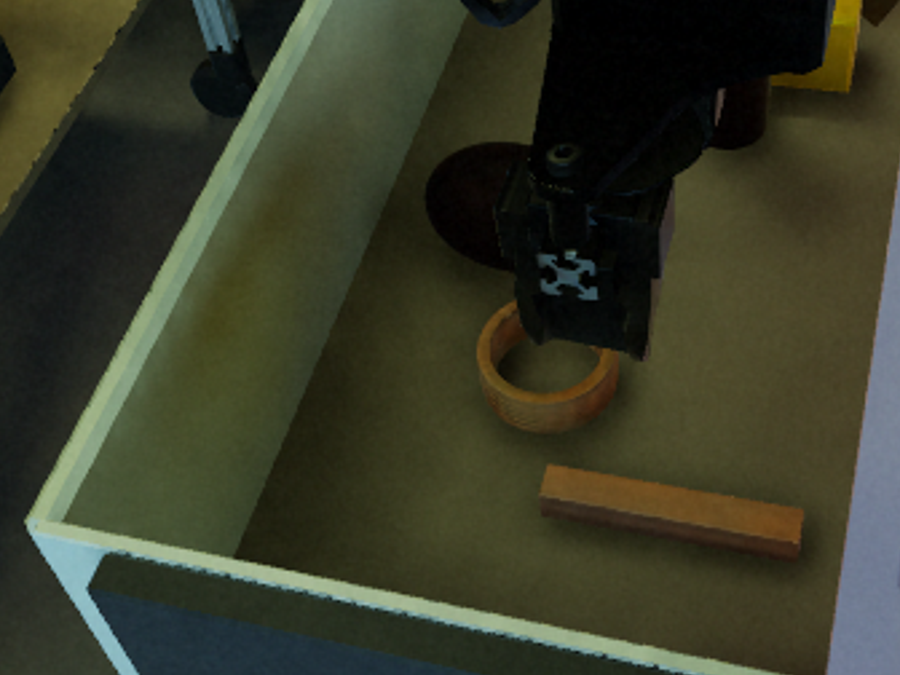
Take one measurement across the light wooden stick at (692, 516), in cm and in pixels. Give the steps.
Physical size ≈ 6.8 cm
Opposite edges: (541, 489), (800, 536)
Size in the image = √((800 − 541)² + (536 − 489)²) = 263 px
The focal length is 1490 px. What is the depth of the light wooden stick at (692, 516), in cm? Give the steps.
Depth = focal length × physical size ÷ size in the image = 1490 × 6.8 ÷ 263 = 38.5 cm
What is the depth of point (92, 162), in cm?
117.7
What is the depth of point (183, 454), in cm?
36.9
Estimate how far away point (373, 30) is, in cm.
45.8
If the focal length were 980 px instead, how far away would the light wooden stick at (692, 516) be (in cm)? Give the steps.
Depth = focal length × physical size ÷ size in the image = 980 × 6.8 ÷ 263 = 25.3 cm
